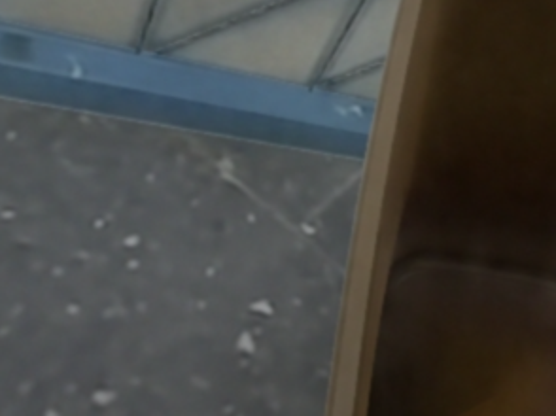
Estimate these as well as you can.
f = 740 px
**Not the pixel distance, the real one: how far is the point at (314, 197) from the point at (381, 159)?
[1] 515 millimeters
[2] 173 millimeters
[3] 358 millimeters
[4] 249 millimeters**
[3] 358 millimeters

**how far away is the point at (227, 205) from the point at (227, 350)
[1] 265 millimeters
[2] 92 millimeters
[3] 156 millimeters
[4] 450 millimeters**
[2] 92 millimeters

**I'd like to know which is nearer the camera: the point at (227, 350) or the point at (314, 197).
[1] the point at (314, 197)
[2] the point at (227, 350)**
[2] the point at (227, 350)

